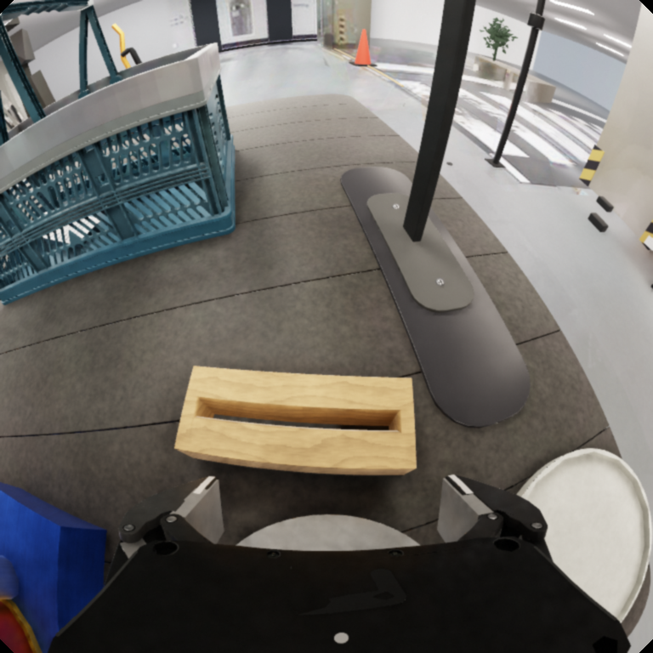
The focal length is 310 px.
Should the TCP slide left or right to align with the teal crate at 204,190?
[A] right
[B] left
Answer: [B]
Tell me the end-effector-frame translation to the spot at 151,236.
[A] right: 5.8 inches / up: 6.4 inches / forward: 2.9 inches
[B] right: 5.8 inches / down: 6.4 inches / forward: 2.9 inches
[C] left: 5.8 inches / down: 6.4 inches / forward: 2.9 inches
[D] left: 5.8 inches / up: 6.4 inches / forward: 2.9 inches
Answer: [D]
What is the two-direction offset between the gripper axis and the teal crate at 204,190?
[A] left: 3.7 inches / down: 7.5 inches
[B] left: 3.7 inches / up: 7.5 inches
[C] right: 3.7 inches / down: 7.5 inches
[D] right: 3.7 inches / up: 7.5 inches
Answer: [B]
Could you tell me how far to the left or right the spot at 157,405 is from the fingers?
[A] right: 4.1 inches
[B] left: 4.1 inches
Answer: [B]
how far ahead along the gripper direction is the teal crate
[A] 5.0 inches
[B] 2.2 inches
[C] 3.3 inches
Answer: [B]
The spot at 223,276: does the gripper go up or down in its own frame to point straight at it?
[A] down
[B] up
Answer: [B]
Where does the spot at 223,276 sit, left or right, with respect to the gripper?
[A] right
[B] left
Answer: [B]
